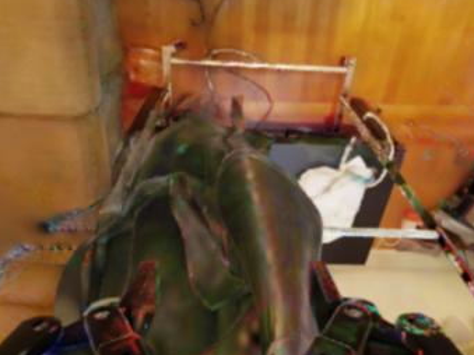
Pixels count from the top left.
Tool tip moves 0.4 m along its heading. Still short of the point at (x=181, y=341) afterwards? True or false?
false
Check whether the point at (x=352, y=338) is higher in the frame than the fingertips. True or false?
false
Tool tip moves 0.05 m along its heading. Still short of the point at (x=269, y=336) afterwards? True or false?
true
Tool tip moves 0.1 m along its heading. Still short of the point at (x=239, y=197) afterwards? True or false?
true
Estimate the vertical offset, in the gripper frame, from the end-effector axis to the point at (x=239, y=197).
0.048 m down
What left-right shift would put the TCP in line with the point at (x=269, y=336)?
0.028 m right
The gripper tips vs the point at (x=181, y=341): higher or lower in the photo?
higher
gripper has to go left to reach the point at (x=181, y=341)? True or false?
true
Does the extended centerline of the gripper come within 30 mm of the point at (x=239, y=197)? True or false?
false
